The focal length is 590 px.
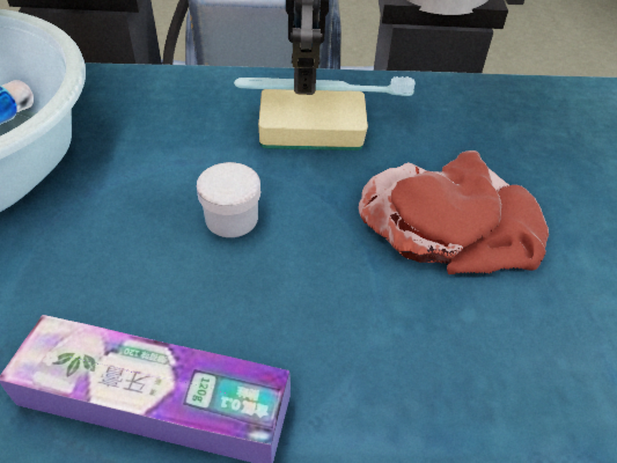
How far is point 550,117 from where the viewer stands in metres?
0.682

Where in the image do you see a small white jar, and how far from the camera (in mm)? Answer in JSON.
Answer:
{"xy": [247, 223], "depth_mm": 533}

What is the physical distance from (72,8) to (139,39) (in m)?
0.098

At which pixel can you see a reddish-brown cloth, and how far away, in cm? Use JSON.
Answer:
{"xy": [464, 215], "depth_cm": 52.2}

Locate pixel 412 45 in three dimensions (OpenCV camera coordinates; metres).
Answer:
(0.146, -0.261, 0.829)

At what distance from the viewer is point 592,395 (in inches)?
17.57

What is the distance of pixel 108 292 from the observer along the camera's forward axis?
0.497 m

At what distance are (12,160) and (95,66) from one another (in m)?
0.247

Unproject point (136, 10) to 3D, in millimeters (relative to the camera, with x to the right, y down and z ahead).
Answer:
(-232, -297, 807)

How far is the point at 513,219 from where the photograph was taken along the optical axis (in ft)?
1.768

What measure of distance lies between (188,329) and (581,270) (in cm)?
34.9

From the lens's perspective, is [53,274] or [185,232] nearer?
[53,274]

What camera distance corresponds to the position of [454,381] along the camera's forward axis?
451 millimetres

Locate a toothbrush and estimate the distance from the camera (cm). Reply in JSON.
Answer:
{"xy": [401, 83], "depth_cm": 60.5}

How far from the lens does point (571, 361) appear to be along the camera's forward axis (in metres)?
0.465

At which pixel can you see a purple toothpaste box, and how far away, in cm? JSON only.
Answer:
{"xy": [244, 402], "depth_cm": 39.2}

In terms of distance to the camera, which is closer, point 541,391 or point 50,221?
point 541,391

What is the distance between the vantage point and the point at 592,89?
28.48 inches

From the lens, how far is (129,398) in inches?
15.40

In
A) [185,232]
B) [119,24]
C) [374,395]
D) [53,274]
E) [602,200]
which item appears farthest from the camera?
[119,24]

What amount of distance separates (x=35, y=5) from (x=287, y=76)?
36.8 cm
